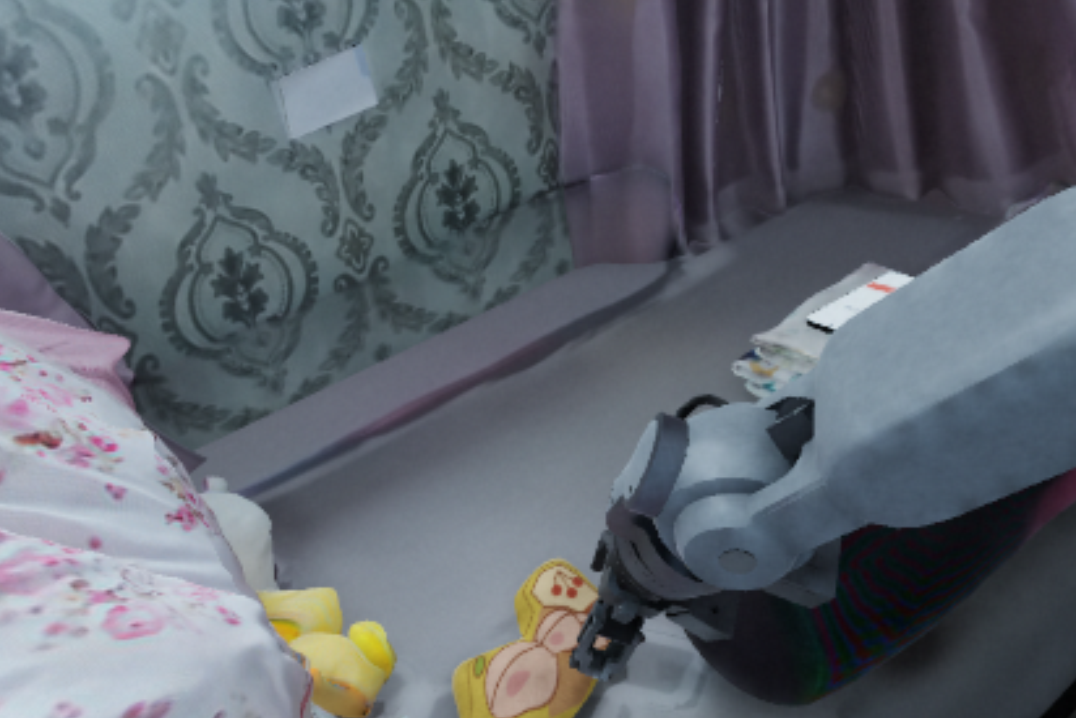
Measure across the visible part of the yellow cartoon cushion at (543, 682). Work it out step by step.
True size ≈ 8.9 cm
Edge pixels: (499, 647), (578, 710)
Size in pixels = sqrt((578 - 499)^2 + (710 - 647)^2) = 101 px
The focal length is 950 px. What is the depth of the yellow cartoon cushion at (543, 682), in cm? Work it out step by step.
Distance from the camera = focal length * true size / size in pixels = 950 * 8.9 / 101 = 83.7 cm
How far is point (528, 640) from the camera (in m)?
0.86
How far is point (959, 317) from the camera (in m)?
0.41
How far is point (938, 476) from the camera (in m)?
0.42
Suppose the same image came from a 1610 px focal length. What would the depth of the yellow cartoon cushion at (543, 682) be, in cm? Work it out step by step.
Distance from the camera = focal length * true size / size in pixels = 1610 * 8.9 / 101 = 141.9 cm
